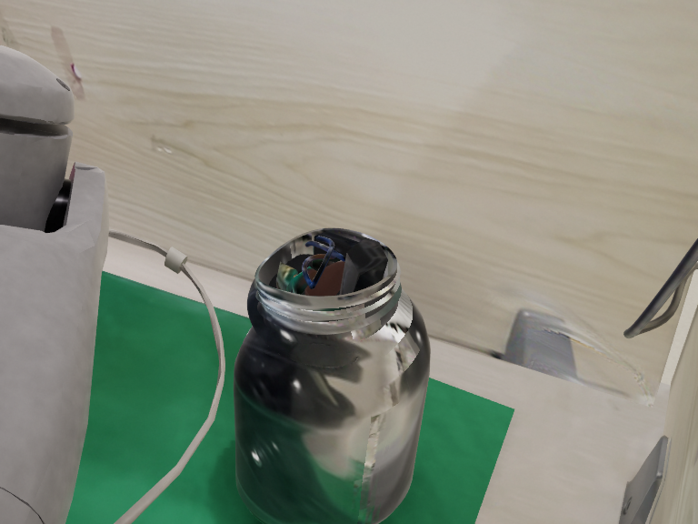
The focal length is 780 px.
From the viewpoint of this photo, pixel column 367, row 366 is fourteen inches away.
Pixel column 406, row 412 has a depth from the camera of fifteen inches.
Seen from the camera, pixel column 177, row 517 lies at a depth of seventeen inches.
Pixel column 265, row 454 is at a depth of sixteen inches.
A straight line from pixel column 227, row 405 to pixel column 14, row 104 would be twelve inches long.
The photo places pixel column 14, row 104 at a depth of nine inches.
